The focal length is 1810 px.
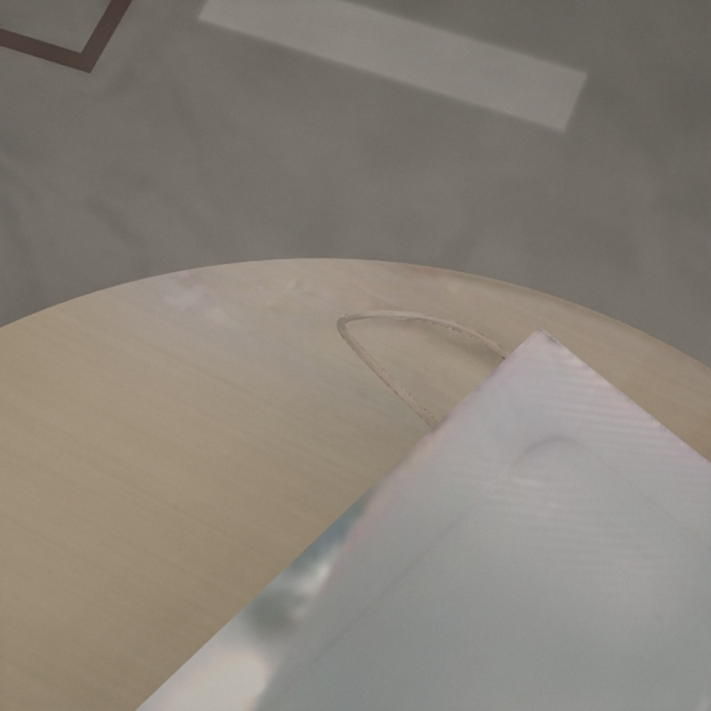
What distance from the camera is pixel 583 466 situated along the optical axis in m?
1.027

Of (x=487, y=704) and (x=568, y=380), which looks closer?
(x=487, y=704)

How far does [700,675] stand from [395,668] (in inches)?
6.42

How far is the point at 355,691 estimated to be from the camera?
97.1 cm

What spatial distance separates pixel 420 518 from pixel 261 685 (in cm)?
12.9

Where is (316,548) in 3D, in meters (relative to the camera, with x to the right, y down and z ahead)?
(-0.022, 0.107, 1.008)

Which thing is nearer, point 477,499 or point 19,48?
point 477,499

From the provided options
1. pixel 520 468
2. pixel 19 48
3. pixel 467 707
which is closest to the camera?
pixel 467 707

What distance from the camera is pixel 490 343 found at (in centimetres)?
129.8

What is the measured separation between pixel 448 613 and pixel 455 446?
0.326 ft

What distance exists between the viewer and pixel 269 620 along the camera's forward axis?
0.989m

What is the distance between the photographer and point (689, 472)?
1023 millimetres

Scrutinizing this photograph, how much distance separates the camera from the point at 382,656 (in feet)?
3.212

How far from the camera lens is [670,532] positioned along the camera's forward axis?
3.306 feet

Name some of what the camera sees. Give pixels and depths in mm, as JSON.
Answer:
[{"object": "microwave power cord", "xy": [406, 399], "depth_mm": 1143}]

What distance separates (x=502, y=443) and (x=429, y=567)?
0.086 metres

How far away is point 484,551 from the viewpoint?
100.5 centimetres

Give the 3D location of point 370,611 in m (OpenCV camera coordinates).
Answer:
(0.008, 0.140, 0.991)
